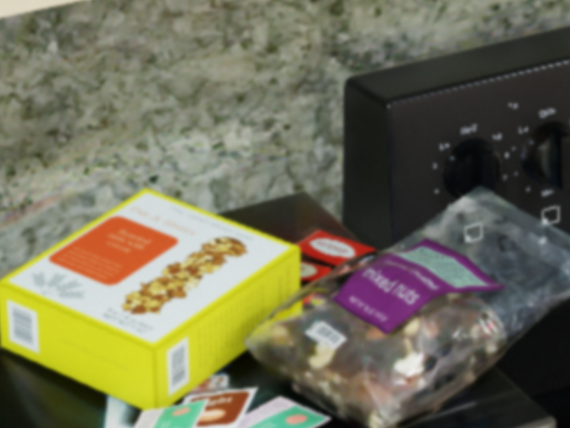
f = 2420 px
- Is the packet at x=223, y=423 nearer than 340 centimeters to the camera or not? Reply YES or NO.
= YES
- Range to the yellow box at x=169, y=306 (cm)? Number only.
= 154
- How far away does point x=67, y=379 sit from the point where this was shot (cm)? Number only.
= 155
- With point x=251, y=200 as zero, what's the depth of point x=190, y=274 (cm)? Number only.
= -30
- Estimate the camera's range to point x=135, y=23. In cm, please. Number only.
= 175
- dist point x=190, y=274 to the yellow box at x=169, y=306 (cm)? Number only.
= 4
